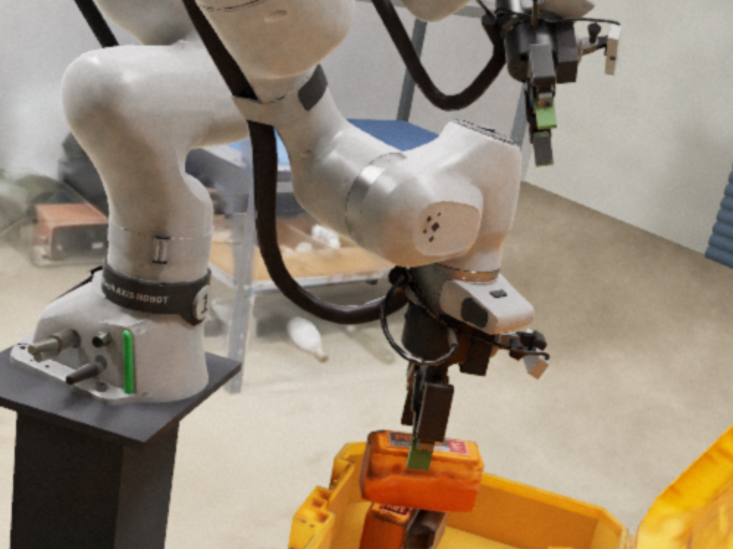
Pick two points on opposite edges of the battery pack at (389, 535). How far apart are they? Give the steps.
True size ≈ 8.3 cm
Edge pixels: (362, 530), (437, 545)
Size in the image = √((437 - 362)² + (545 - 530)²) = 76 px
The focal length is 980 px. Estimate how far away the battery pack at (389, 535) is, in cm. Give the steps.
Depth = focal length · true size / size in the image = 980 · 8.3 / 76 = 107.0 cm
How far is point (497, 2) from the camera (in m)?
1.27
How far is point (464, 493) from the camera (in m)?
1.04
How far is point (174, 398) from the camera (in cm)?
112.7
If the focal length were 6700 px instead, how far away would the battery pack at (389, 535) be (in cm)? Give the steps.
Depth = focal length · true size / size in the image = 6700 · 8.3 / 76 = 731.7 cm
